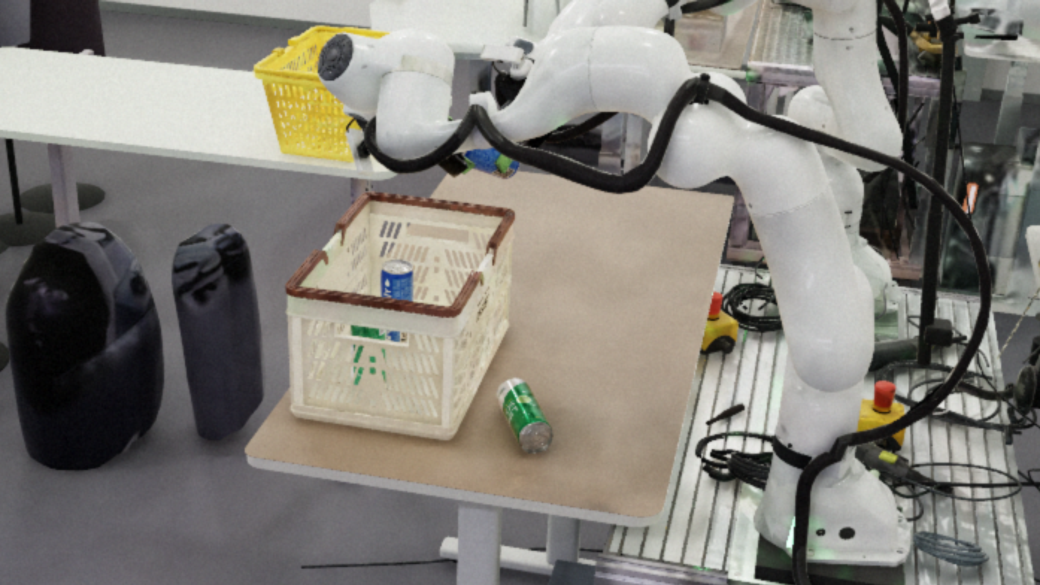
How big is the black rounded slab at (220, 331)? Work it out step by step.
Actual span: about 53.7 cm
Endpoints: (204, 227), (237, 431)
Span in pixels = sqrt((237 - 204)^2 + (431 - 227)^2) = 207 px
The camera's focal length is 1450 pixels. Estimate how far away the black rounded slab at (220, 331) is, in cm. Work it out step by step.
Depth = focal length * actual span / span in pixels = 1450 * 53.7 / 207 = 376.2 cm
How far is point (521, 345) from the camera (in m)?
2.349
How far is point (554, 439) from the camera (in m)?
2.094
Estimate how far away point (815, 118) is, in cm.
266.6
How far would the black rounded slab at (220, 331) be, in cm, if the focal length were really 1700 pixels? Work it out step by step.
Depth = focal length * actual span / span in pixels = 1700 * 53.7 / 207 = 441.0 cm
